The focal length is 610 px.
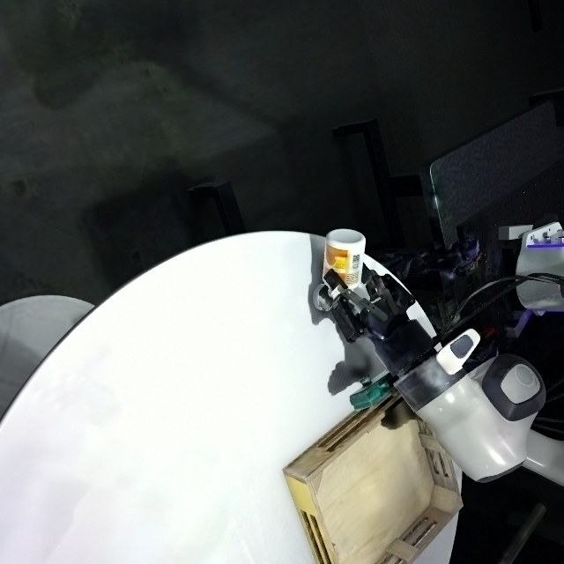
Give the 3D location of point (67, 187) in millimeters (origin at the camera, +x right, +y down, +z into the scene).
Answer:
(-603, -266, 1716)

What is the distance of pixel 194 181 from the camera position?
198.3 centimetres

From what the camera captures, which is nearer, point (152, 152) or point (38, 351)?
point (38, 351)

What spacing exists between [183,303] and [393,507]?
55.7 centimetres

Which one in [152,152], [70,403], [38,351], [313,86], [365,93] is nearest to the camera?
[70,403]

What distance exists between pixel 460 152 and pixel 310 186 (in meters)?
1.170

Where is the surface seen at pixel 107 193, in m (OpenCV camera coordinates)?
(-0.514, -0.260, 1.793)

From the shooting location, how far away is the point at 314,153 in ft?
7.598

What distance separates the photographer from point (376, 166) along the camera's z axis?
2.227 m

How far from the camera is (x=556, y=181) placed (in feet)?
4.629

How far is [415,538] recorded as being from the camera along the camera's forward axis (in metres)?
1.056

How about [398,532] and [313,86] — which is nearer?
[398,532]

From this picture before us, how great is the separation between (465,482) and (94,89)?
65.49 inches

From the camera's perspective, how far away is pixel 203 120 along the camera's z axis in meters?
1.990

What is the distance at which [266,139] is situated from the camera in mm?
2164

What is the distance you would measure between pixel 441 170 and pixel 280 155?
44.92 inches

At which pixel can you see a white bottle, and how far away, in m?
(346, 256), 0.843 m

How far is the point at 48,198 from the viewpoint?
5.529 ft
